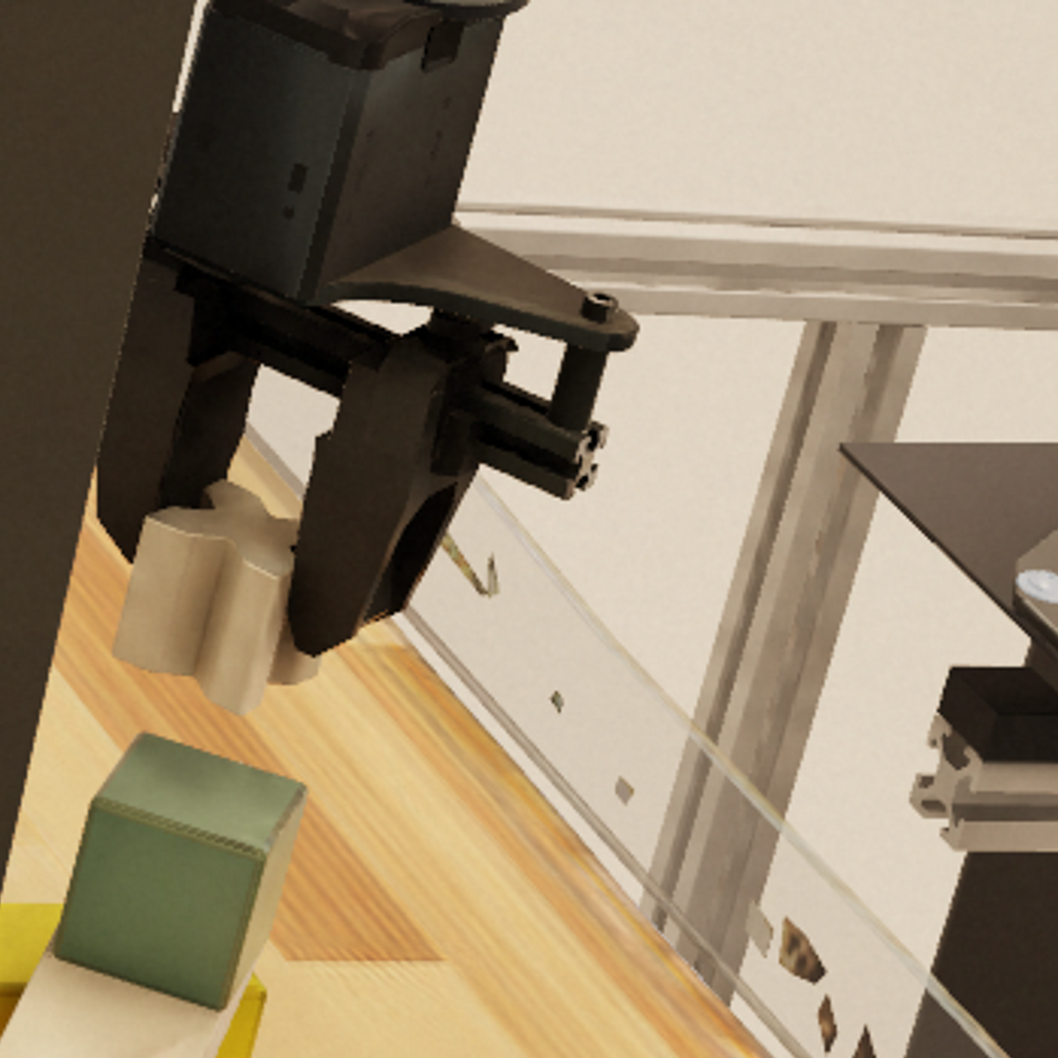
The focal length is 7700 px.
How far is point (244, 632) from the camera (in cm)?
117.9
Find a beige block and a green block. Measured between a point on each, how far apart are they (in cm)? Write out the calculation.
Beige block: at (234, 644), depth ≈ 118.1 cm
Green block: at (177, 901), depth ≈ 118.9 cm
Difference in the image plane ≈ 4.1 cm
Depth difference = 118.9 - 118.1 = 0.8 cm
Straight-line distance = sqrt(difference in the image plane^2 + depth difference^2) = sqrt(4.1^2 + 0.8^2) = 4.2 cm
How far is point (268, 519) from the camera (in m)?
1.19
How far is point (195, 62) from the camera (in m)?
1.13
